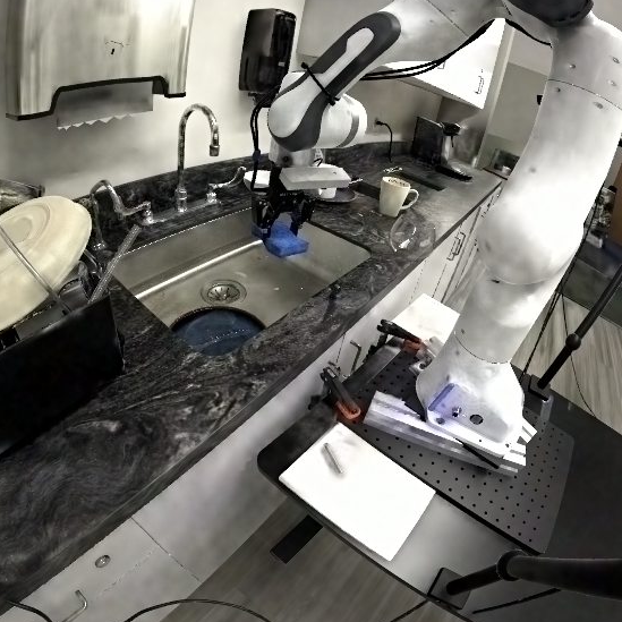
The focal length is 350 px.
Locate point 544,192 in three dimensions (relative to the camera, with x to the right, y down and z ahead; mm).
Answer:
(248, -126, 297)

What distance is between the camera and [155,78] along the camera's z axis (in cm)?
47.1

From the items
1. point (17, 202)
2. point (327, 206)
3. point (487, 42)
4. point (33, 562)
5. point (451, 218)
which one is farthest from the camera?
point (487, 42)

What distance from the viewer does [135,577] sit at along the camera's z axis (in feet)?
1.33

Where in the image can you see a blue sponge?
(286, 245)

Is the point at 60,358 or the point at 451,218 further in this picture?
the point at 451,218

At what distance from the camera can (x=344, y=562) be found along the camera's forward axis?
0.96m

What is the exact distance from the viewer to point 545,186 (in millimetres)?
297

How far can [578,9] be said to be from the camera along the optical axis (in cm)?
18.1

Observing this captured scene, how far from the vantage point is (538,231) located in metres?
0.29

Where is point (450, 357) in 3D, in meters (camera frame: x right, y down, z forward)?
(0.218, 0.074, 0.512)

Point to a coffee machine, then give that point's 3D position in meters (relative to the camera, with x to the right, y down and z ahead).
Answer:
(426,136), at (0.662, -1.004, 1.751)

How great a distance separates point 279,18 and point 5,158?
735mm

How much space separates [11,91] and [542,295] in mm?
889

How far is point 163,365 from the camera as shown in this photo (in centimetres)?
46.9

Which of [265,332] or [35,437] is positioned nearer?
[35,437]

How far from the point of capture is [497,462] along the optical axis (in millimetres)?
478

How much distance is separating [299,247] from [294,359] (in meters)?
0.28

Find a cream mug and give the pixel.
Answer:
(398,194)

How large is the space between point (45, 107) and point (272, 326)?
520 mm
